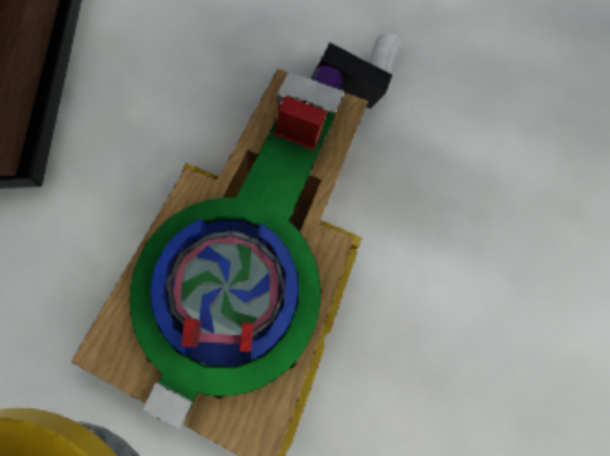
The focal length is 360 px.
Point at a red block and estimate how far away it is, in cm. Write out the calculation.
Location: (294, 112)
Opposite edges: (278, 113), (322, 129)
Size in pixels = √((322 − 278)² + (129 − 113)²) = 47 px
Real size ≈ 2.2 cm
Depth = focal length × real size / size in pixels = 360 × 2.2 / 47 = 16.9 cm
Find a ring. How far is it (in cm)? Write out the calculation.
Location: (215, 354)
Opposite edges: (152, 286), (296, 299)
Size in pixels = √((296 − 152)² + (299 − 286)²) = 145 px
Real size ≈ 6.1 cm
Depth = focal length × real size / size in pixels = 360 × 6.1 / 145 = 15.1 cm
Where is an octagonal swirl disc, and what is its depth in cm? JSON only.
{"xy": [229, 295], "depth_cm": 15.8}
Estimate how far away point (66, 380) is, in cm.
18.1
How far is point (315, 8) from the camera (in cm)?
28.6
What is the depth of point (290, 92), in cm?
19.5
